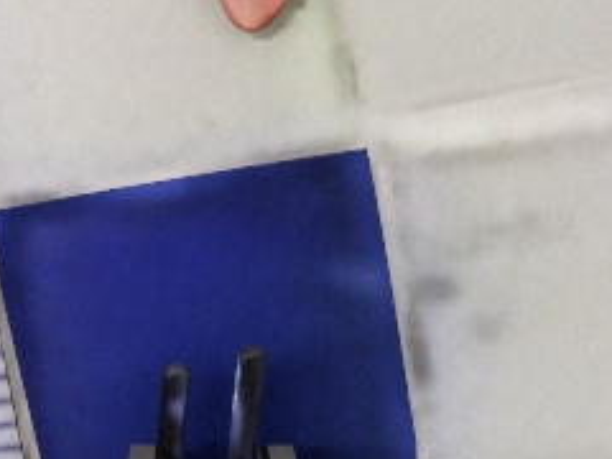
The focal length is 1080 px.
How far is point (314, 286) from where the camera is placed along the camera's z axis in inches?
9.03

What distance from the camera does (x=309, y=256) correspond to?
0.228 meters

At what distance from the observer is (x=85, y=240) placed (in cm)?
22.3

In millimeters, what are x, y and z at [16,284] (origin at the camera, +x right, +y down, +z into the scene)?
(-61, 12, 225)

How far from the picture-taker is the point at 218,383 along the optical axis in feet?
0.765

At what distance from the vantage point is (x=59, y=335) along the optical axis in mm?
228

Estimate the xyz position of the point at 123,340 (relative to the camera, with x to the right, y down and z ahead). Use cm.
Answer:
(-3.9, 2.4, 22.9)

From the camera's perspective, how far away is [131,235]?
0.224 meters

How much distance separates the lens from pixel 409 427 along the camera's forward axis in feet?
0.783

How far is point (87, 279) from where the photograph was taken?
225 millimetres

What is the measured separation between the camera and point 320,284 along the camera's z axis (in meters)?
0.229
